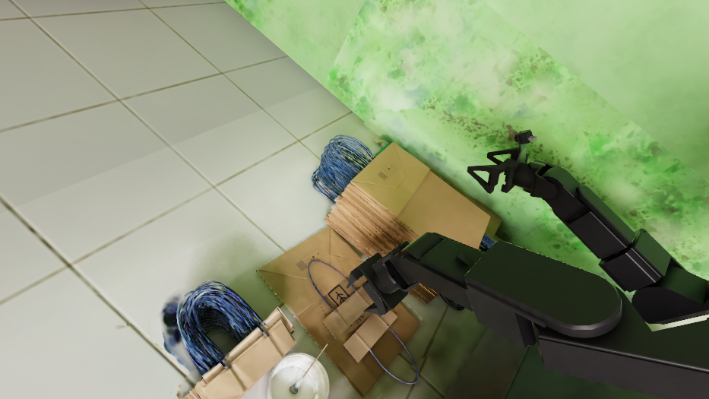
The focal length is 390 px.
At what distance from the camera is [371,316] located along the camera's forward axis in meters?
0.84

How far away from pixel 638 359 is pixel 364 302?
0.55 metres

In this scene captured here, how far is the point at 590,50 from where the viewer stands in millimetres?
931

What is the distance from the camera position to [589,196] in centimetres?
80.6

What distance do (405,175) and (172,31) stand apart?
81.3cm

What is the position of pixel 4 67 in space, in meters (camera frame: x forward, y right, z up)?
(0.816, -0.722, 0.272)

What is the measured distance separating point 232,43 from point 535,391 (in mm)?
1235

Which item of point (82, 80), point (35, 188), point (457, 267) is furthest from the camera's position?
point (82, 80)

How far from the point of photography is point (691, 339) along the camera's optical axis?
354mm

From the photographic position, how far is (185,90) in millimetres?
1021

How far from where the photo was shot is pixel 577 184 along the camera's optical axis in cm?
83.7

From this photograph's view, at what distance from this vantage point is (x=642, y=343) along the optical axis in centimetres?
36.8

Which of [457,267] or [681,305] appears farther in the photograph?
[681,305]

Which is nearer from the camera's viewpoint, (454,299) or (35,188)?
(454,299)

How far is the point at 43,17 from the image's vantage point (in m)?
0.95

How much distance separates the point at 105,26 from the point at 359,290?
0.95 m

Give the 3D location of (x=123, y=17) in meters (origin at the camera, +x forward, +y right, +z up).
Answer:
(1.091, -0.637, 0.502)
